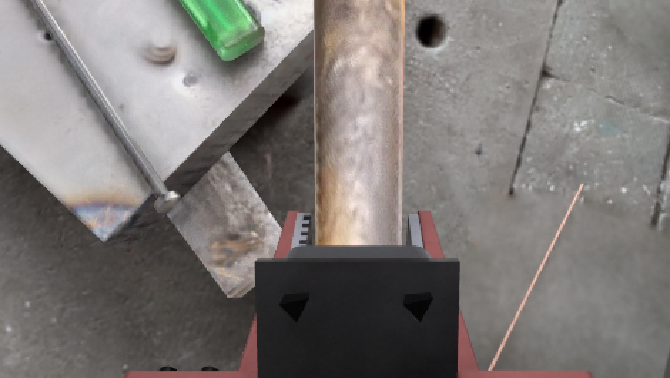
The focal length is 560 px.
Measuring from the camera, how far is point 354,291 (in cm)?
7.4

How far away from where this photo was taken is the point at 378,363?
0.075 metres

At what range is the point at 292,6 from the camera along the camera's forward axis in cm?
26.2

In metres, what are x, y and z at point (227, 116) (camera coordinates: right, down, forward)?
(-0.047, -0.032, 0.249)

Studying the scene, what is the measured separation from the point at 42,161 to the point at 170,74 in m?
0.066

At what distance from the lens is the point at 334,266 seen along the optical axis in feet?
0.243

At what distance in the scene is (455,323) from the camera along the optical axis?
0.074 metres

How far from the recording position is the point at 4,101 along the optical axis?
25.8 cm

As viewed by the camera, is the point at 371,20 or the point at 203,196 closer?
the point at 371,20

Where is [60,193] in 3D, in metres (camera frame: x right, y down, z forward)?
(-0.116, 0.002, 0.244)

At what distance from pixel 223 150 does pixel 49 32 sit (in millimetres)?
92

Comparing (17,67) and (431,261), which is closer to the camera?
(431,261)

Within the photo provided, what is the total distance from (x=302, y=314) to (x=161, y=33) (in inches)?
8.65

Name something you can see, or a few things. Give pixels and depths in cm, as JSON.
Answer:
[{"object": "small support block", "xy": [244, 231], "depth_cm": 26.8}, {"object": "thin metal rod", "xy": [90, 84], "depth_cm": 25.0}]

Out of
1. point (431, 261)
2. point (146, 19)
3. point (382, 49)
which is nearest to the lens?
point (431, 261)

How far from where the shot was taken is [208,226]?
26.8 centimetres

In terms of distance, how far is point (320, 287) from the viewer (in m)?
0.074

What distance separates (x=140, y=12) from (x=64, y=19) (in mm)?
35
